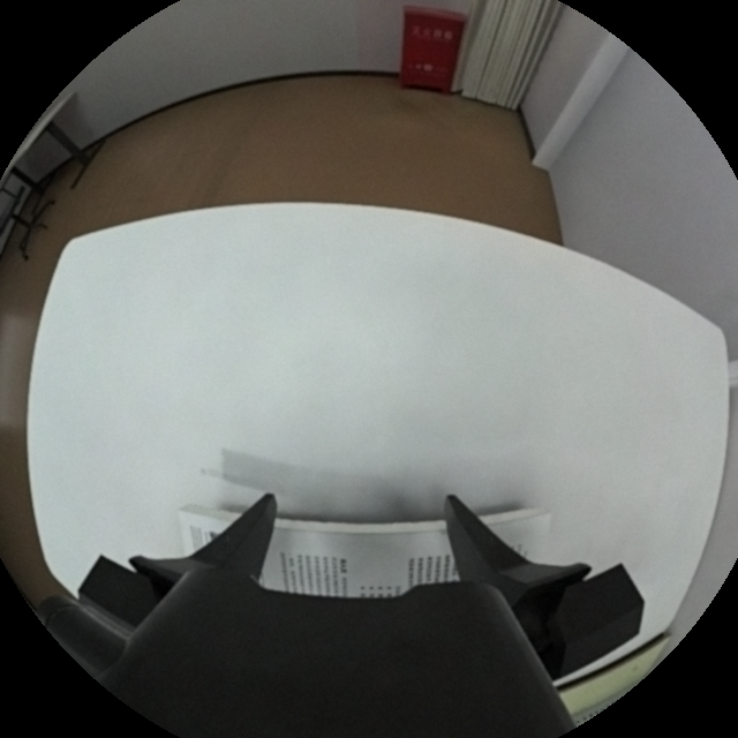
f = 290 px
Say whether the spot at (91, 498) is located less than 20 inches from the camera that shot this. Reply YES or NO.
YES
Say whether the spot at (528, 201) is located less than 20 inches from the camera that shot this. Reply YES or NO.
NO
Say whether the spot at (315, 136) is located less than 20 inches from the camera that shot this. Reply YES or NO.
NO
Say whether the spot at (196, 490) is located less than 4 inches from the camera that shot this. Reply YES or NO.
NO
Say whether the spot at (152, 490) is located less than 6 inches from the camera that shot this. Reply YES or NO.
NO
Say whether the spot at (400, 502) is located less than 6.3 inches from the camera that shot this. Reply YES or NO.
NO
